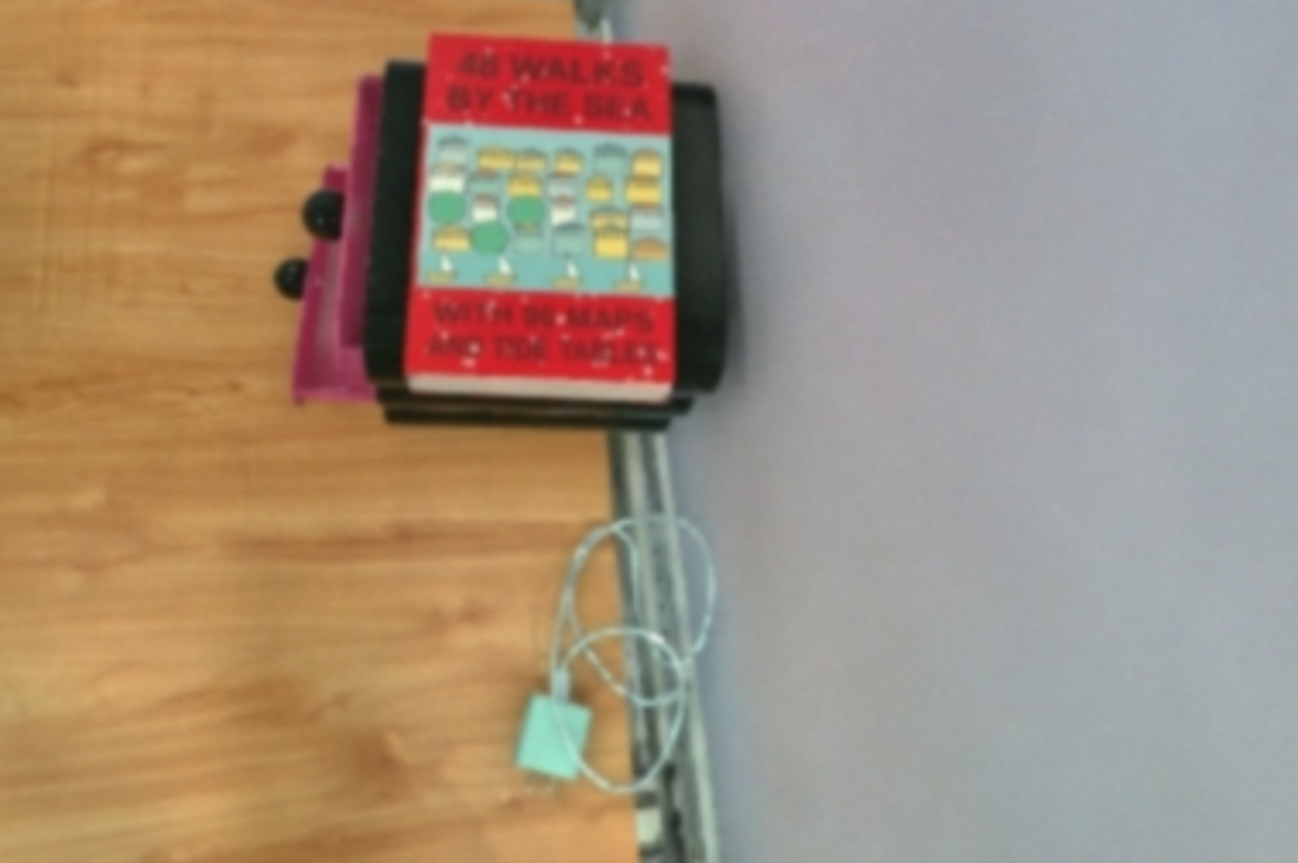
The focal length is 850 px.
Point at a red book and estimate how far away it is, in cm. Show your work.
Pixel: (587, 135)
Edge pixels: (415, 211), (670, 222)
Size in pixels = √((670 - 415)² + (222 - 211)²) = 255 px
True size ≈ 13.3 cm
Depth = focal length × true size / size in pixels = 850 × 13.3 / 255 = 44.3 cm
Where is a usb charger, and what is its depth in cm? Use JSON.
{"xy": [539, 738], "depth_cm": 53.5}
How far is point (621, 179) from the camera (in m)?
0.450
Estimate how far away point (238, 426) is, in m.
0.595
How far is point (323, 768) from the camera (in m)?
0.541
